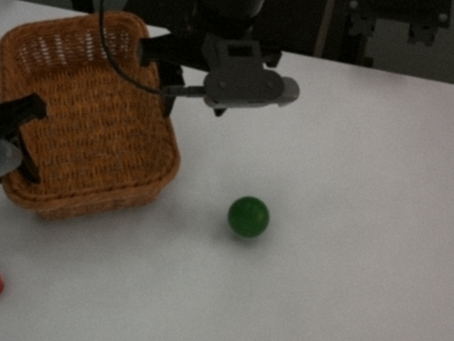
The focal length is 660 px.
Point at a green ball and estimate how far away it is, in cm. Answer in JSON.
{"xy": [250, 214], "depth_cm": 67.8}
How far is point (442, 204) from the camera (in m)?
0.73
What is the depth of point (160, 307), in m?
0.67
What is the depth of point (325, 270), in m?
0.69
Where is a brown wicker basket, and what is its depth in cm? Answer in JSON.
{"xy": [114, 197], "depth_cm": 66.9}
